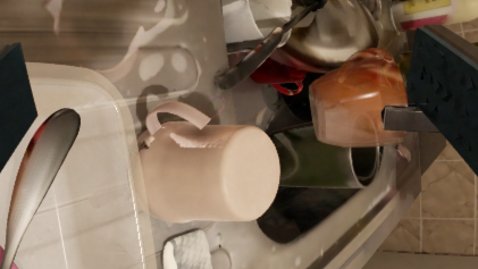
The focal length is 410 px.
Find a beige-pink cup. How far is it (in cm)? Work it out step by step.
Pixel: (243, 188)
Edge pixels: (207, 115), (209, 220)
Size in the image = √((209 - 207)² + (220 - 115)²) = 105 px
True size ≈ 7.3 cm
Distance from the camera = focal length · true size / size in the image = 410 · 7.3 / 105 = 28.5 cm
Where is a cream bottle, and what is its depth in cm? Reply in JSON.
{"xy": [445, 7], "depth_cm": 75.7}
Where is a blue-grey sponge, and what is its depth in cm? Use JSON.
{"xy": [181, 259], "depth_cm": 32.7}
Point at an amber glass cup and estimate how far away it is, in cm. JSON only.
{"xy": [361, 77], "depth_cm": 34.3}
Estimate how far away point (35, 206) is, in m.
0.222
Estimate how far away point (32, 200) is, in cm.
22.1
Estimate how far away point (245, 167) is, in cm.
26.7
